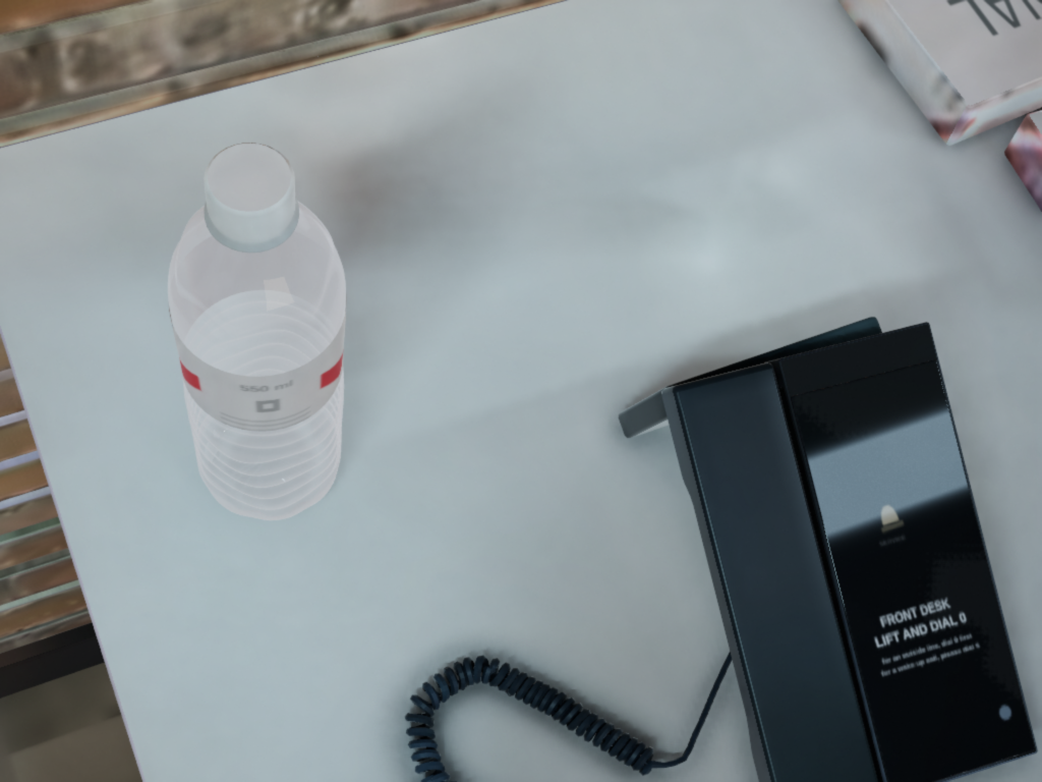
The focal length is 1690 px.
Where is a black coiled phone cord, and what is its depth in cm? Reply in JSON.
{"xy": [508, 684], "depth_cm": 72.6}
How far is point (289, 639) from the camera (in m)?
0.736
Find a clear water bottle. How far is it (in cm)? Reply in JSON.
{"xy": [270, 322], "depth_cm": 60.6}
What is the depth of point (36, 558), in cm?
128.3
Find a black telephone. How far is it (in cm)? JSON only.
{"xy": [843, 422], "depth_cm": 71.1}
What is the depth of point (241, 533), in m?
0.757
